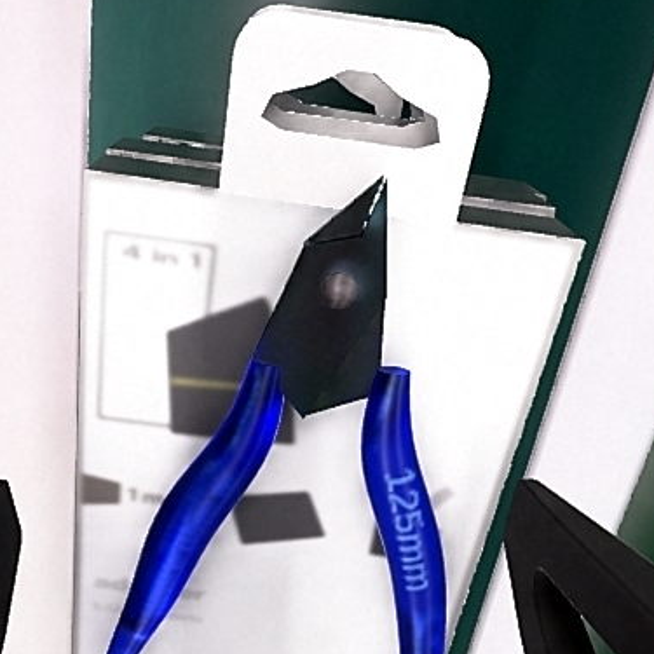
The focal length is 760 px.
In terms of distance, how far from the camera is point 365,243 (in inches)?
5.57

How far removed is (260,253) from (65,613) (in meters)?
0.211

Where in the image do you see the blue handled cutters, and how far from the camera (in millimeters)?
(332, 360), 150 millimeters

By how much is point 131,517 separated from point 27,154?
4.82 inches

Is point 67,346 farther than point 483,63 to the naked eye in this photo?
Yes

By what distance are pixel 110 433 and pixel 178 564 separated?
33 millimetres

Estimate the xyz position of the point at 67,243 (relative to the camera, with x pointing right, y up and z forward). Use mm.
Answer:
(-82, 26, 238)

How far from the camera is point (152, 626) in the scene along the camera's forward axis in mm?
171

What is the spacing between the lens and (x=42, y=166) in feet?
0.755

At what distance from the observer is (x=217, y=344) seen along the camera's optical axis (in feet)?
0.502

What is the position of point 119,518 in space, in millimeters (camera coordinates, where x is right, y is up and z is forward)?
(-48, -44, 167)

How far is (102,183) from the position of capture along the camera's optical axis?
0.140m

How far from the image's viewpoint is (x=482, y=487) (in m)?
0.168

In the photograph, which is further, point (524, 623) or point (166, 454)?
point (166, 454)

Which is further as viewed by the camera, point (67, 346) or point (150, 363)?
point (67, 346)

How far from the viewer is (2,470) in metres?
0.264

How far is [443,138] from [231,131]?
37mm

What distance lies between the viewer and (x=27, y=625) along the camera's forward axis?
28.8 centimetres
